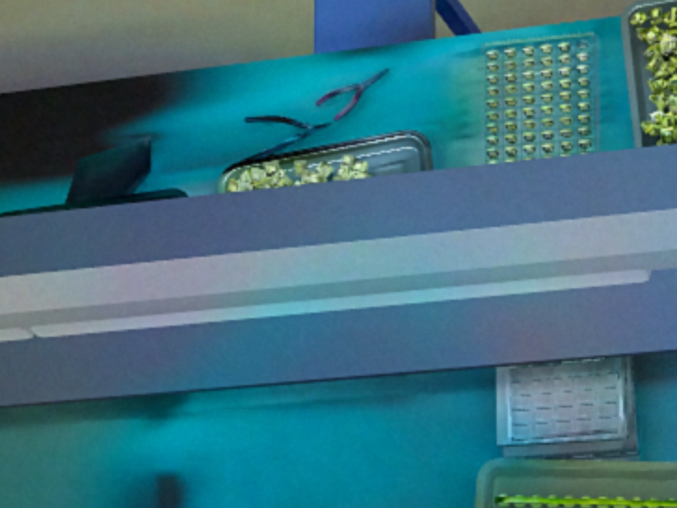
Of the clear blister tray @ 503,120 and point 194,32, the camera is closer to the clear blister tray @ 503,120.
Measured from the camera, point 30,144 is 377cm away.
The straight-line distance between point 482,434 and the clear blister tray @ 503,120 is 55cm.
The camera sees point 164,414 at a depth of 349cm.
